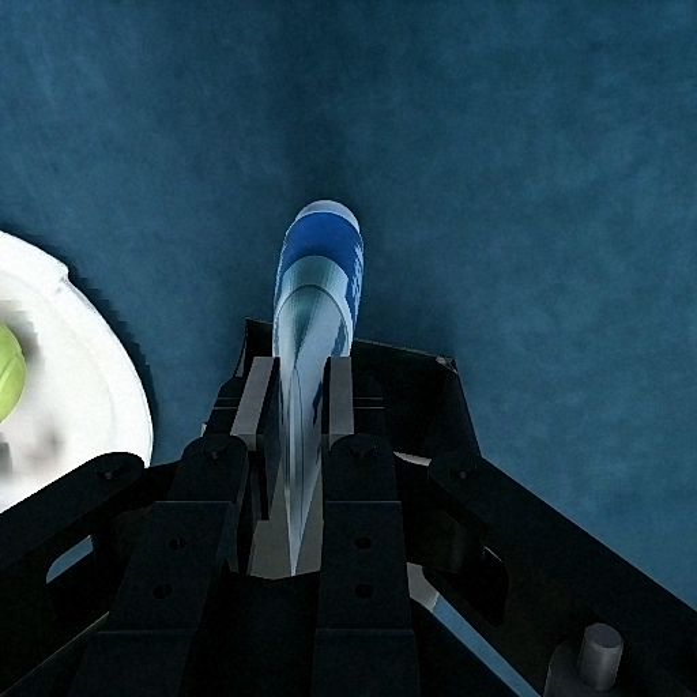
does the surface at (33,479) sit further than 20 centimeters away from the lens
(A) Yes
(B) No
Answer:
(A)
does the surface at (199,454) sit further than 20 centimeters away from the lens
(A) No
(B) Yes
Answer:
(A)
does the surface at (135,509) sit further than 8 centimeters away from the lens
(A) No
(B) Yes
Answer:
(B)
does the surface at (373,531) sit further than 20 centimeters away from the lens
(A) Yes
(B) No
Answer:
(B)
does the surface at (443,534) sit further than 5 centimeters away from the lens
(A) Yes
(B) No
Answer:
(A)
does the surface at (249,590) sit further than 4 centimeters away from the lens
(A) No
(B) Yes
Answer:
(B)
